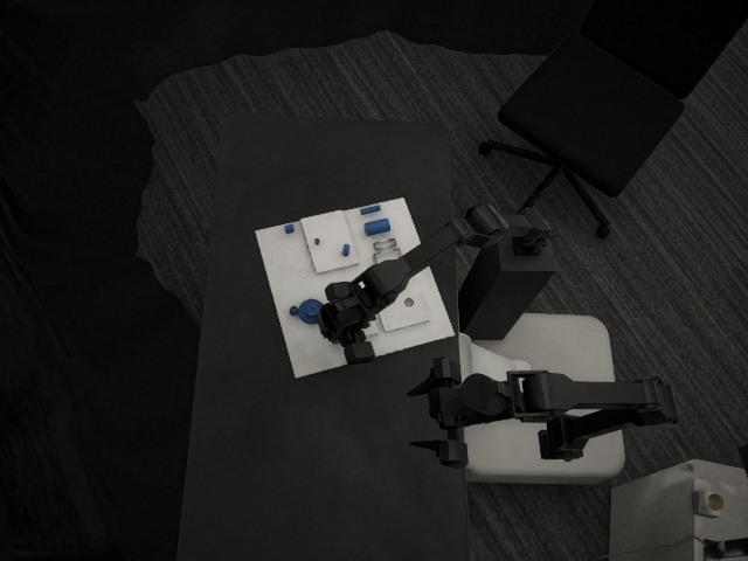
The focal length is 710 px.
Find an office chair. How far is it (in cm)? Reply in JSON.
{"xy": [627, 47], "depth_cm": 240.0}
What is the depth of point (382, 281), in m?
1.38
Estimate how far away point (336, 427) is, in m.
1.55
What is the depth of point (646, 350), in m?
2.51
